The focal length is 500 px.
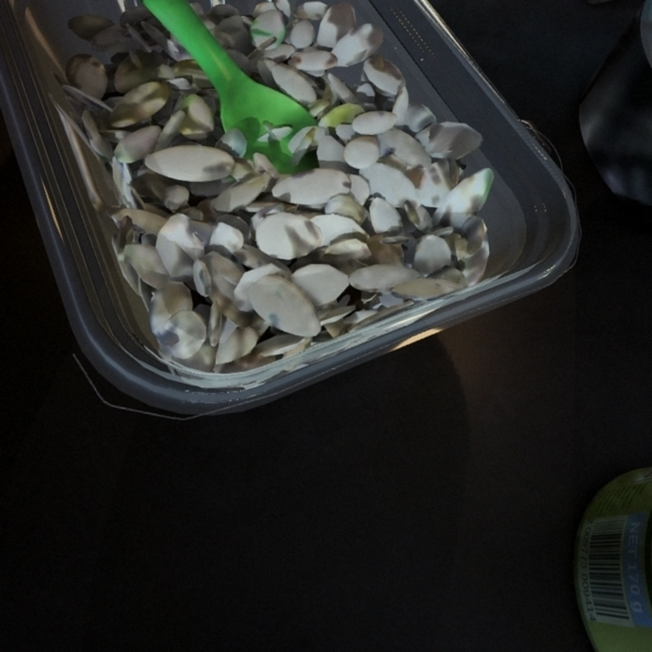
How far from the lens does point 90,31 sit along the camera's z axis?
0.188 m

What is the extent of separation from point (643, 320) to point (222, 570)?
0.194m

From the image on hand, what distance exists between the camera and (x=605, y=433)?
0.191 metres

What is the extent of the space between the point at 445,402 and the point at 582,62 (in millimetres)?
228

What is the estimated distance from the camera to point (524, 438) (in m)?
0.185

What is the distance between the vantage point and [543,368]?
19.9 centimetres

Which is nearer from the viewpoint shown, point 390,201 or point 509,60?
point 390,201

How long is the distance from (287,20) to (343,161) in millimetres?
94

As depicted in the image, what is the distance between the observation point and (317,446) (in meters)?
0.173

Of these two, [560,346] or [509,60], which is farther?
[509,60]

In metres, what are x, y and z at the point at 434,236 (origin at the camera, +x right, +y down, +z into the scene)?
(0.032, -0.027, 0.151)

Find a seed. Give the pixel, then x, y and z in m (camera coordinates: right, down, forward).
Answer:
[300, 30], at (-0.010, -0.120, 0.205)

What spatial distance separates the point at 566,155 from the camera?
0.252 meters

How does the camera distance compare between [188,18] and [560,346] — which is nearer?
[188,18]

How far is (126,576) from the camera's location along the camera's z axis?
149 millimetres

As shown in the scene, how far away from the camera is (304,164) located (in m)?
0.177

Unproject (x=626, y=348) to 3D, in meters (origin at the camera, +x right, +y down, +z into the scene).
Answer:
(0.124, 0.009, 0.208)

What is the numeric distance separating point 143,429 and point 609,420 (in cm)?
17.1
